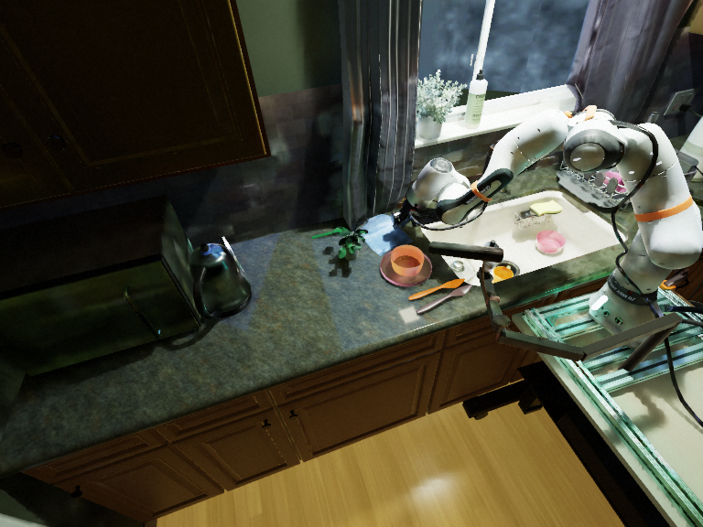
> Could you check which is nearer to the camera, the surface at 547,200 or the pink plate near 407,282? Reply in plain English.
The nearer one is the pink plate near 407,282.
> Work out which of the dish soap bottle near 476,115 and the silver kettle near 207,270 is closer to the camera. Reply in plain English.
The silver kettle, I think.
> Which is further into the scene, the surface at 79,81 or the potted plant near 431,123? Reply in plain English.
The potted plant near 431,123 sits farther back.
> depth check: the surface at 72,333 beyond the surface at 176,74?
Yes
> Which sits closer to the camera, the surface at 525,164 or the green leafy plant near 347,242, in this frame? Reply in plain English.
The surface at 525,164 is in front.
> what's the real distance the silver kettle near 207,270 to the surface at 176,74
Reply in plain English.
Looks like 530 mm.
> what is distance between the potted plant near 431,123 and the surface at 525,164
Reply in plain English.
I'd say 473 mm.
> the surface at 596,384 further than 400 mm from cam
Yes
